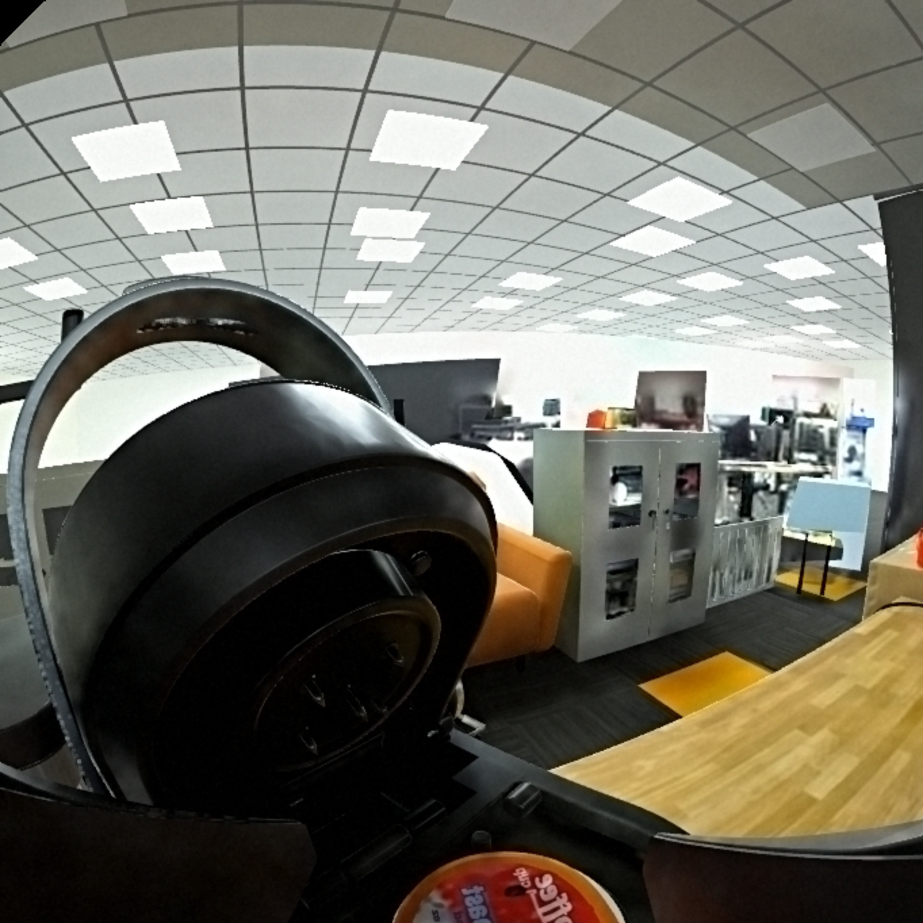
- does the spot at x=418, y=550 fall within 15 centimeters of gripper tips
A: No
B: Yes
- B
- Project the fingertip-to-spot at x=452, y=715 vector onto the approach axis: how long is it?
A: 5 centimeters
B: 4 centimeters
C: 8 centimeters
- C
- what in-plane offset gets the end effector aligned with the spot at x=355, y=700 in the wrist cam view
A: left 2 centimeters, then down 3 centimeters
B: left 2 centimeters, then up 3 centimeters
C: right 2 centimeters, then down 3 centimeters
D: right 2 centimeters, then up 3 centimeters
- B
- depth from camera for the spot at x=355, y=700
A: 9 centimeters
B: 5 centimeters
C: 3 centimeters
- A
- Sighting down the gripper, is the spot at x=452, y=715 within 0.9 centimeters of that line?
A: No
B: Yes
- A
